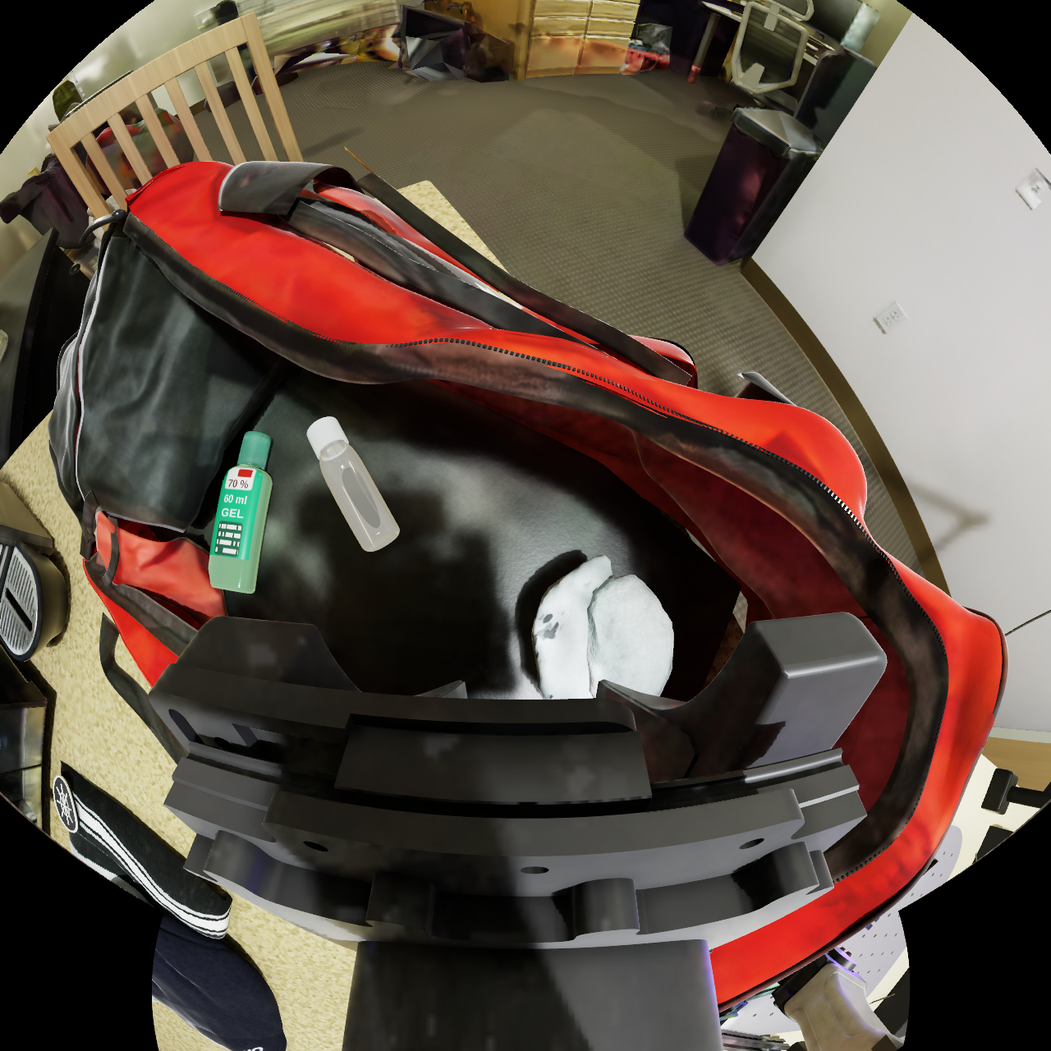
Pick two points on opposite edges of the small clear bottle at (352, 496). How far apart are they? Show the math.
True size ≈ 2.7 cm
Opposite edges: (338, 505), (375, 484)
Size in the image = √((375 − 338)² + (505 − 484)²) = 43 px
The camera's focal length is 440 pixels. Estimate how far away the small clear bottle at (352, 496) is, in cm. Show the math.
Distance from the camera = focal length × true size ÷ size in the image = 440 × 2.7 ÷ 43 = 27.6 cm
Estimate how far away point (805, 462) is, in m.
0.126
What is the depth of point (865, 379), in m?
1.217
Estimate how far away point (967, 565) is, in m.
1.055
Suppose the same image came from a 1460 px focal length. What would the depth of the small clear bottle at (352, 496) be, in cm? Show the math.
Distance from the camera = focal length × true size ÷ size in the image = 1460 × 2.7 ÷ 43 = 91.7 cm
